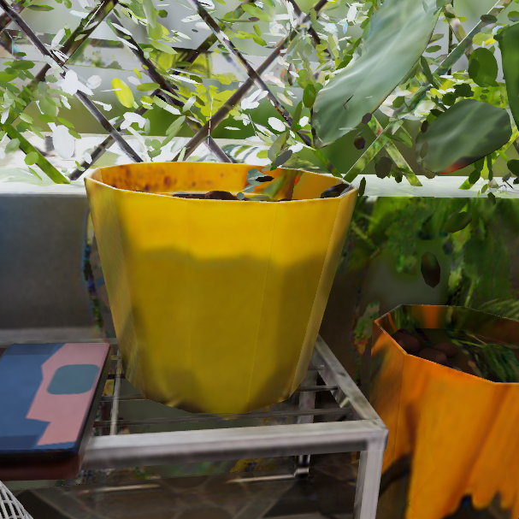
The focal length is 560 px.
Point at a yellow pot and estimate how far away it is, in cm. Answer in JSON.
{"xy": [256, 312], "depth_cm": 37.2}
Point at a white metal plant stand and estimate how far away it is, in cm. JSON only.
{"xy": [153, 451], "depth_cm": 36.8}
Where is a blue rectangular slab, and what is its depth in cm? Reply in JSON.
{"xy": [17, 418], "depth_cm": 35.3}
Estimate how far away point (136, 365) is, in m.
0.418
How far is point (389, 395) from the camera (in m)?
0.488
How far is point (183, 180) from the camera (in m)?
0.518
